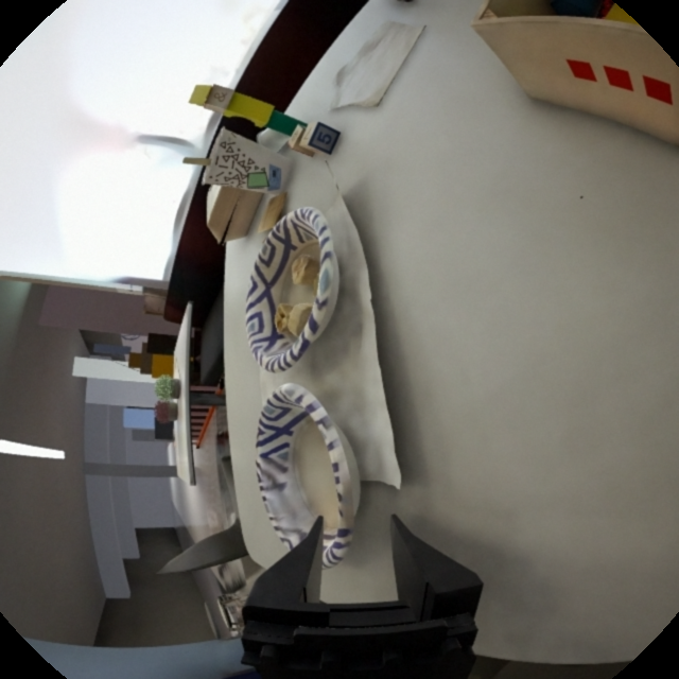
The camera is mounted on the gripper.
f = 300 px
Is the wooden alphabet block seen at (212, 103) in excess of 13 cm from the lens? Write 1 for yes and 0 for no.
1
From this vantage point, how far off is the spot at pixel (413, 361) (centimeters)? Answer in a sentence.
The camera is 17.8 cm from the spot at pixel (413, 361).
How far does the camera sit from the white paper napkins seen at (354, 80) (centimeters)? Tell me briefly.
Estimated at 26.2 cm.
Is the camera closer to the paper cup seen at (270, 176) than to the patterned paper dish seen at (283, 243)? Write 1 for yes and 0 for no.
0
Please tell me the depth of the spot at pixel (370, 576) as seen from the camera. (Unit: centimeters) Answer in a sentence.
The camera is 17.9 cm from the spot at pixel (370, 576).
Checking: how far is the spot at pixel (266, 492) from my camera right now (centimeters)? Answer in a sentence.
It's roughly 25.8 cm from the lens.
